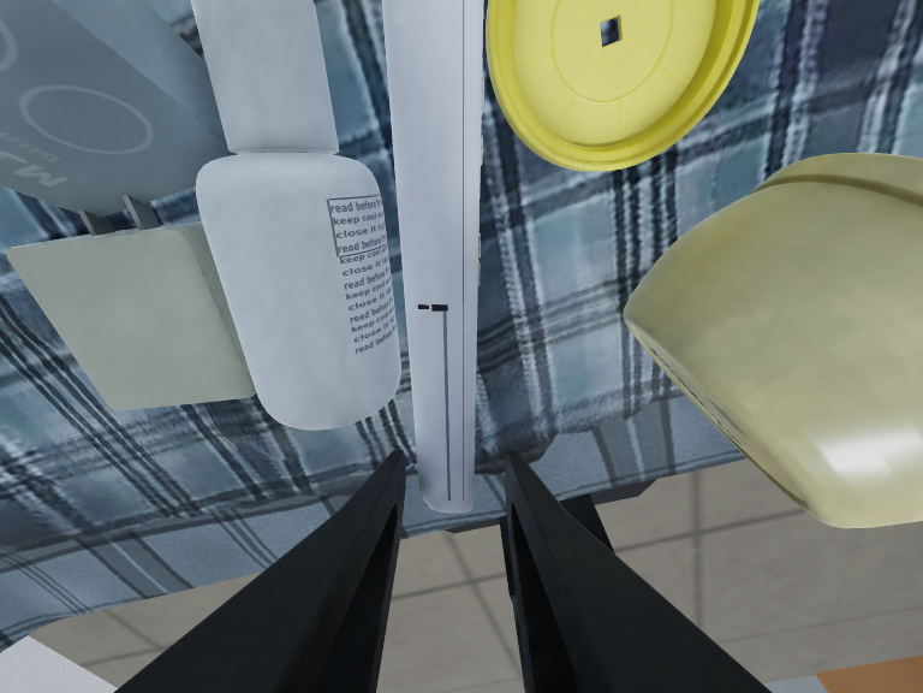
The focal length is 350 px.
Aiming the end effector at point (588, 61) requires, in the camera image, a move up.
Measured left/right from the fingertips, the pale square adapter seen at (140, 319) sits 8.3 cm to the left.
Horizontally, point (588, 61) is offset from the gripper to the right.
The lateral and vertical move bringing the gripper in line with point (126, 199) is 8.1 cm to the left and 7.6 cm up.
Relative to the end effector, point (206, 90) falls on the left.
In the gripper frame, the pale square adapter seen at (140, 319)'s up/down displacement from the approach line is 4.7 cm up.
The approach-axis offset between the TCP and the pale square adapter seen at (140, 319) is 0.5 cm.
